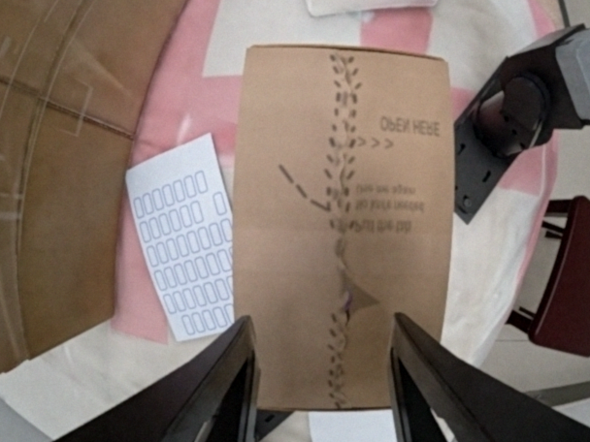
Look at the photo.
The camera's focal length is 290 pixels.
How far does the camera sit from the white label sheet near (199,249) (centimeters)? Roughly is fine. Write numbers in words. twenty-seven centimetres
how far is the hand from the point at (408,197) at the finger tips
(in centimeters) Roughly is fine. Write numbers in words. eight centimetres
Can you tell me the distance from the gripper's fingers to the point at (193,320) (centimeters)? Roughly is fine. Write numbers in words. twenty-three centimetres
